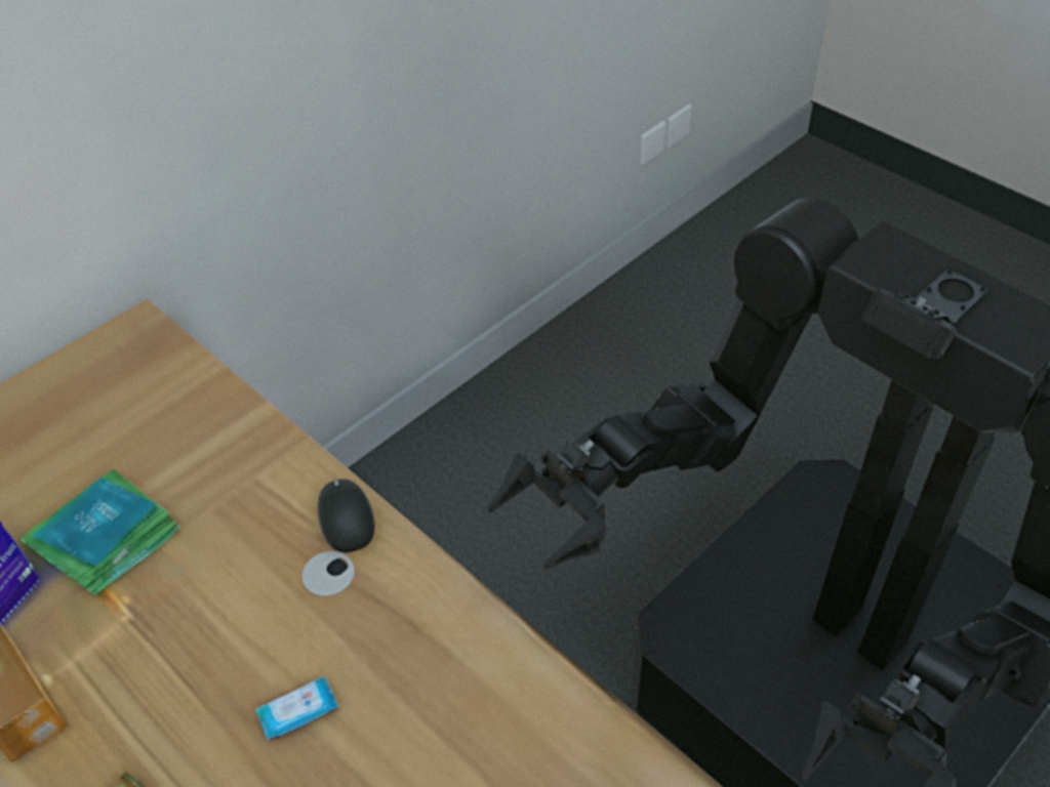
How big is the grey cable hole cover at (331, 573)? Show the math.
Actual size ~ 6.8 cm
Edge pixels: (302, 573), (353, 573)
Apparent size = 353 - 302 = 51 px
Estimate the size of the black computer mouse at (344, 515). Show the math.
Actual size ~ 10.7 cm
Edge pixels: (333, 480), (356, 550)
Apparent size = sqrt((356 - 333)**2 + (550 - 480)**2) = 74 px
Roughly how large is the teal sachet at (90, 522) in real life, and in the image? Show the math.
Actual size ~ 11.6 cm
Edge pixels: (63, 551), (124, 488)
Apparent size = sqrt((124 - 63)**2 + (551 - 488)**2) = 88 px
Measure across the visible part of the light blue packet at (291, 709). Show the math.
Actual size ~ 8.9 cm
Edge pixels: (262, 724), (331, 691)
Apparent size = sqrt((331 - 262)**2 + (724 - 691)**2) = 76 px
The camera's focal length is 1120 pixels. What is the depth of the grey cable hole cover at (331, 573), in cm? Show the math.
Depth = focal length * actual size / apparent size = 1120 * 6.8 / 51 = 149.3 cm
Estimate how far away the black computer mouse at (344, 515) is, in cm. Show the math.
Depth = focal length * actual size / apparent size = 1120 * 10.7 / 74 = 161.9 cm
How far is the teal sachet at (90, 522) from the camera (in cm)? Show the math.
Depth = focal length * actual size / apparent size = 1120 * 11.6 / 88 = 147.6 cm
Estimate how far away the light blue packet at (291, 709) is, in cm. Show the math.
Depth = focal length * actual size / apparent size = 1120 * 8.9 / 76 = 131.2 cm
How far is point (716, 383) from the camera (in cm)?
166.3
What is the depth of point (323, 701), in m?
1.357
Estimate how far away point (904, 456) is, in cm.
163.0
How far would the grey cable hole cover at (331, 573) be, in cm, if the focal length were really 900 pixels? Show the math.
Depth = focal length * actual size / apparent size = 900 * 6.8 / 51 = 120.0 cm
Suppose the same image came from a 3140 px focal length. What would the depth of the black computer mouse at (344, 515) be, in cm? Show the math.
Depth = focal length * actual size / apparent size = 3140 * 10.7 / 74 = 454.0 cm
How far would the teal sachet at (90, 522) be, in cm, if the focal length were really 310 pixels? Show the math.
Depth = focal length * actual size / apparent size = 310 * 11.6 / 88 = 40.9 cm
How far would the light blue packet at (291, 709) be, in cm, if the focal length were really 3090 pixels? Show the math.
Depth = focal length * actual size / apparent size = 3090 * 8.9 / 76 = 361.9 cm
